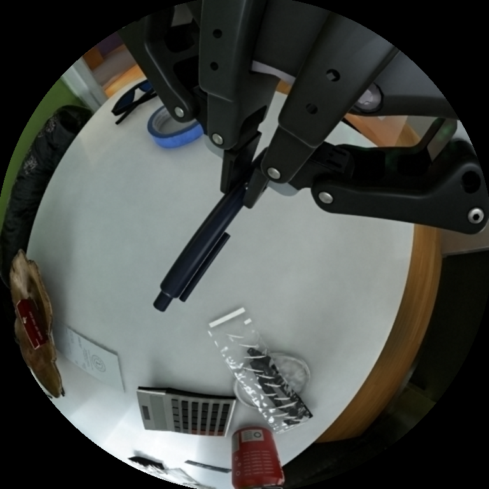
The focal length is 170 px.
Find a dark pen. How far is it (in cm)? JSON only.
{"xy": [226, 212], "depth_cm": 8.8}
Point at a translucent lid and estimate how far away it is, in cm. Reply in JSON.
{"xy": [297, 365], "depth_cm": 17.5}
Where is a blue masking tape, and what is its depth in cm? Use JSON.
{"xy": [172, 139], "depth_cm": 18.7}
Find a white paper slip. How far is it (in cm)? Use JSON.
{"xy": [104, 361], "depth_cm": 15.8}
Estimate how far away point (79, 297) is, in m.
0.171
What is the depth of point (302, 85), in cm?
2.1
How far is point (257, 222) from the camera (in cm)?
19.8
